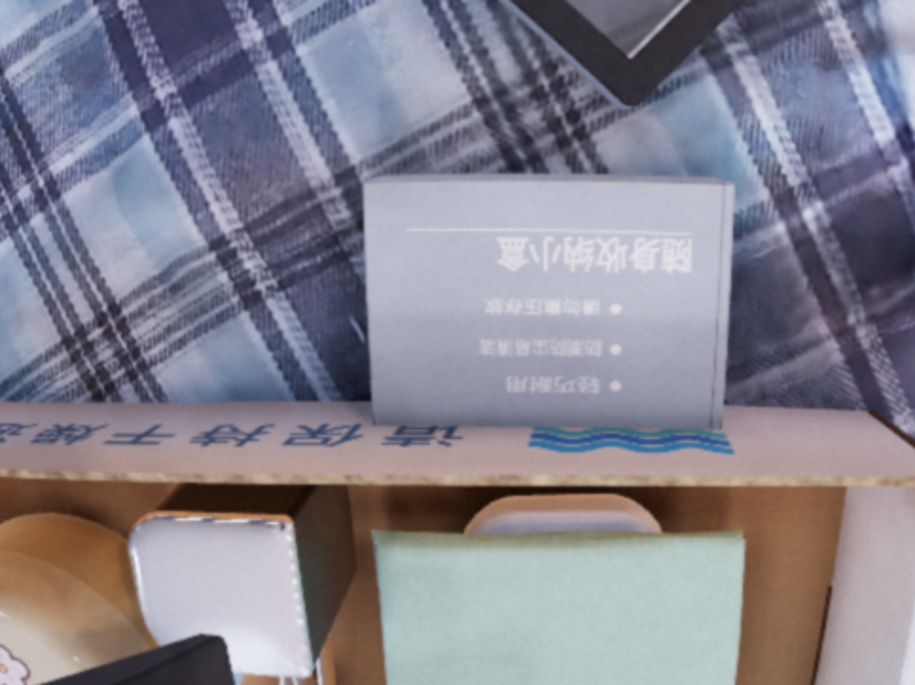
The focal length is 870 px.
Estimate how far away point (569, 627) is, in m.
0.166
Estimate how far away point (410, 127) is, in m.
0.162
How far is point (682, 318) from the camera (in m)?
0.154
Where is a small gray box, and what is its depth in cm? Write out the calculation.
Pixel: (561, 307)
Endpoints: (367, 301), (729, 301)
Apparent size = 729 - 367 = 362 px
Real size: about 6.5 cm
Distance from the camera = focal length * real size / apparent size = 870 * 6.5 / 362 = 15.6 cm
